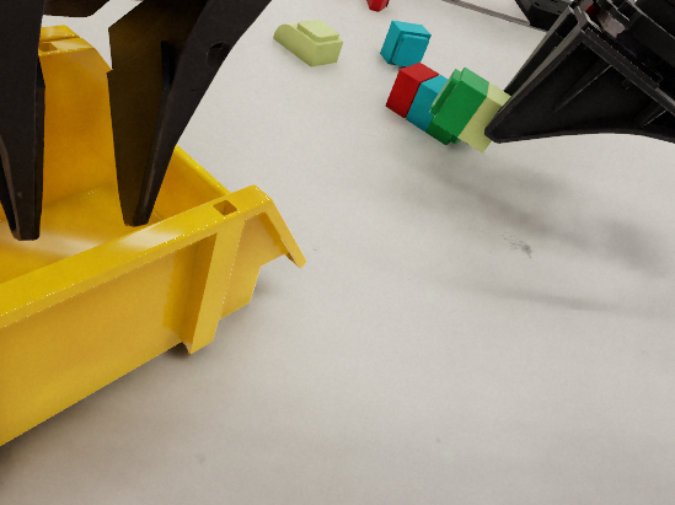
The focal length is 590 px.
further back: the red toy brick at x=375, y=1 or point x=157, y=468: red toy brick at x=375, y=1
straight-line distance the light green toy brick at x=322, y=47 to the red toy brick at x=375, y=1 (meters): 0.172
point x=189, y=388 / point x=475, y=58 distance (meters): 0.481
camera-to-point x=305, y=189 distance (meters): 0.352
